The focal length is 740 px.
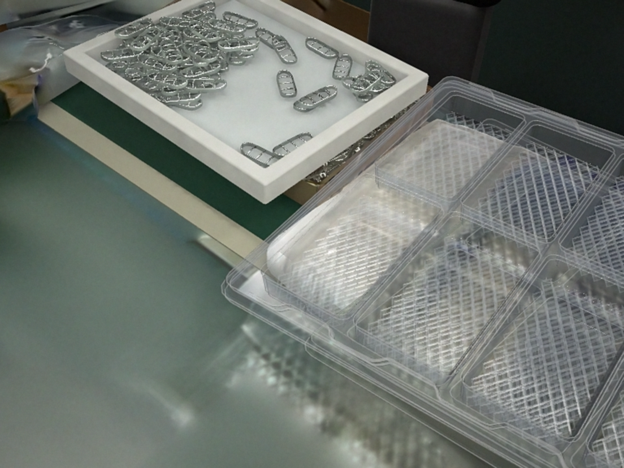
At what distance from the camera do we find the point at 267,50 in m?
0.972

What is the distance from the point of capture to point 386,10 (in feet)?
3.736

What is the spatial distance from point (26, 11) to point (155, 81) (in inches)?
9.70

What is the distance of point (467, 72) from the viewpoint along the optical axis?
1.168 meters

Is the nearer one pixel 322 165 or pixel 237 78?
pixel 322 165

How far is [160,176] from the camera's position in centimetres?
87.5

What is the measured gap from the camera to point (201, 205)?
33.20 inches

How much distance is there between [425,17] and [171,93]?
17.72 inches

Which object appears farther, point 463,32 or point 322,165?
point 463,32

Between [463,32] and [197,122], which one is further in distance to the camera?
[463,32]

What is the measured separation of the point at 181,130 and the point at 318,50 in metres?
0.253

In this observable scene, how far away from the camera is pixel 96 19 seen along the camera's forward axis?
104.9 cm

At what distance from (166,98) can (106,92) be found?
75 mm

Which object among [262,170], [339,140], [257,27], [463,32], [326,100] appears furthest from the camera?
[463,32]

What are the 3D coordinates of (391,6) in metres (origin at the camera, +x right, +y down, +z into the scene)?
(0.121, -0.349, 1.131)

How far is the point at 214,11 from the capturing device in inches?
40.84

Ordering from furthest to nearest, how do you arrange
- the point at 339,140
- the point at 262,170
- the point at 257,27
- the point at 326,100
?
the point at 257,27 > the point at 326,100 > the point at 339,140 > the point at 262,170

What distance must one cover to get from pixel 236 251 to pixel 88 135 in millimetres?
276

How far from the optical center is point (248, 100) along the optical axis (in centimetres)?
89.4

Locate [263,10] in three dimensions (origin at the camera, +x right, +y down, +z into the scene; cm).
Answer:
(-6.8, -31.2, 103.3)

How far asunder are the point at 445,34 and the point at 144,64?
474mm

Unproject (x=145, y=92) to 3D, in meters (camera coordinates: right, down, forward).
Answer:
(-0.198, -0.169, 0.880)

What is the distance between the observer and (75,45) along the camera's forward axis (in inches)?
38.43
